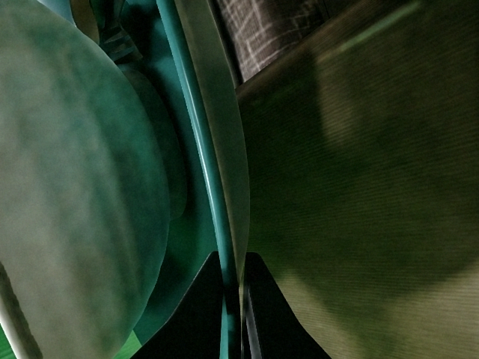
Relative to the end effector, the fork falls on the left.
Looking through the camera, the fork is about 0.148 metres away.
